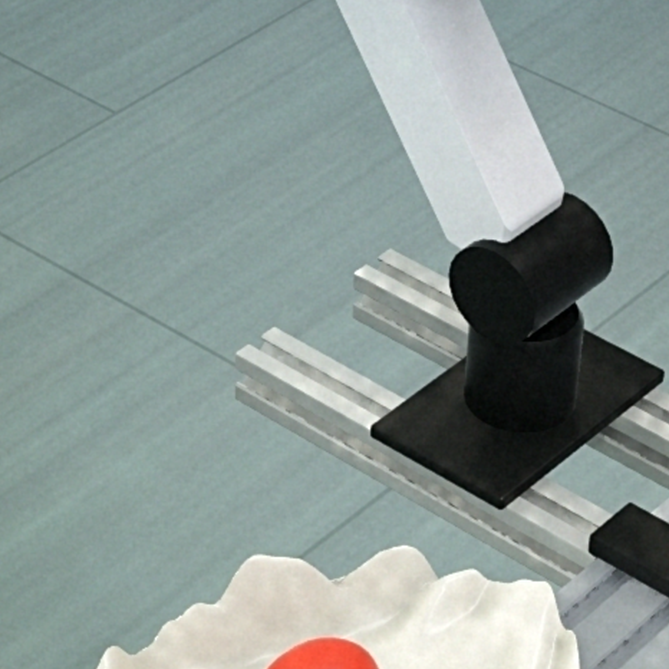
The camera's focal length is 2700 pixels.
Tell me which of point 218,655 and point 372,496 sits nearer to the lens.
=> Point 218,655.
Give the 3D distance separating point 559,579 and point 218,655.
=> Roughly 0.19 m.
Please tell me whether point 251,665 or point 253,455 is farther from the camera.
=> Point 253,455.
How far away from the viewer does point 292,605 sit?
=> Roughly 1.15 m.
Now find how far point 372,496 is from point 292,605.
=> Roughly 1.25 m.
distance point 478,282 and point 253,455
=> Roughly 1.23 m.
